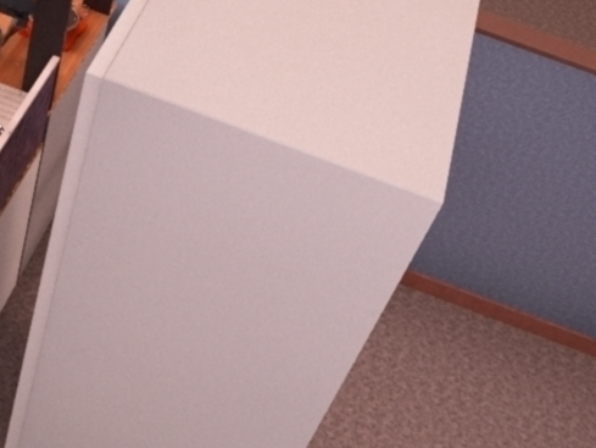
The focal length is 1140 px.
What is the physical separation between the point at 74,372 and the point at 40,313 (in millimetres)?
110

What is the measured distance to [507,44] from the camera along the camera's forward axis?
231.9 centimetres

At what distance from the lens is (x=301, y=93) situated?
1282 millimetres

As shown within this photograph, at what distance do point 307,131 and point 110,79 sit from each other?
0.713 feet

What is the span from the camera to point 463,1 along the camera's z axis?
4.999 ft

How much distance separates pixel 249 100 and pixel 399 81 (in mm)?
202

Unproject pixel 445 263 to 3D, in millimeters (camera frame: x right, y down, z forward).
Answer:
(334, 91, 2703)

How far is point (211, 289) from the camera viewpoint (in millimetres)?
1371

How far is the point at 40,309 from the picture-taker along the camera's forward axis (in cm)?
146.1

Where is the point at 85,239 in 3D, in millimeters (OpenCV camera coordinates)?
(-255, 19, 1359)

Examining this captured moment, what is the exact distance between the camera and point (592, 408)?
266.6 cm

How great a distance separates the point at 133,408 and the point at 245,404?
0.546 ft

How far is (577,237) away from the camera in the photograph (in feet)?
8.48

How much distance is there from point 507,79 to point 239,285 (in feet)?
3.86

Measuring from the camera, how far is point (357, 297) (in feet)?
4.37

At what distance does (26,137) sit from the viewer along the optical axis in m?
1.97

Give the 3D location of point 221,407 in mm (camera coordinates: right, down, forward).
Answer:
(-101, 242, 1506)
